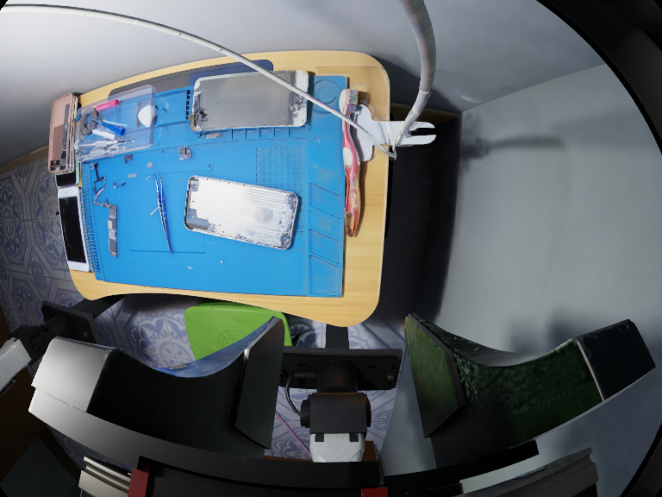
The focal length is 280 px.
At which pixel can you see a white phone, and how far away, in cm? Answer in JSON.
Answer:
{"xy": [75, 257], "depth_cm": 36.8}

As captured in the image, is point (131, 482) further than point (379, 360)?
No

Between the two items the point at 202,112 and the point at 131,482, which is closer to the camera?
the point at 131,482

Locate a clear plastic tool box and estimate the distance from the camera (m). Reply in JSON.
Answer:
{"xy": [143, 135], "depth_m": 0.319}

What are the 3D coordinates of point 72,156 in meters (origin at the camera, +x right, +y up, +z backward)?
(-0.443, 0.157, -0.318)

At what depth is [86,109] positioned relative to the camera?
293mm

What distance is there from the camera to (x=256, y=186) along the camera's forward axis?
34.6 centimetres

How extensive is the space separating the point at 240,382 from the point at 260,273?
0.311 meters

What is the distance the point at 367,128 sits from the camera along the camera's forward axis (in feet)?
1.078

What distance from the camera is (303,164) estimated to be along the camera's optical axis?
344 mm

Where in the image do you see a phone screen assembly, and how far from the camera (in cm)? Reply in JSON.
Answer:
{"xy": [240, 103], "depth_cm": 30.8}

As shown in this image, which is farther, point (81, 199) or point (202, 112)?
point (81, 199)

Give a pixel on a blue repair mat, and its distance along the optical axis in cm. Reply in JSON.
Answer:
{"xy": [137, 249], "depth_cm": 37.7}

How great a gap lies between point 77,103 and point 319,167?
450 mm

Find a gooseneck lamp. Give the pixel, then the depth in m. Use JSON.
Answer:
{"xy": [377, 130], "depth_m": 0.327}

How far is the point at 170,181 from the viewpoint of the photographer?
0.349 m

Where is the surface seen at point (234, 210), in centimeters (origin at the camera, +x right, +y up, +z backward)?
(-13.0, 5.0, -35.9)

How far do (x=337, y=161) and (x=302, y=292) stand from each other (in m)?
0.185

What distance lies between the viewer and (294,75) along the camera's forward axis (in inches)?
11.75

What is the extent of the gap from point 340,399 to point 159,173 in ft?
1.292

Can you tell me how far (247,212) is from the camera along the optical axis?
0.359 meters

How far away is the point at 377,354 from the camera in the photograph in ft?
1.383

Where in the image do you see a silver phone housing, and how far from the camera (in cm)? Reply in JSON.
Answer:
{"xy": [209, 207], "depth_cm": 35.7}
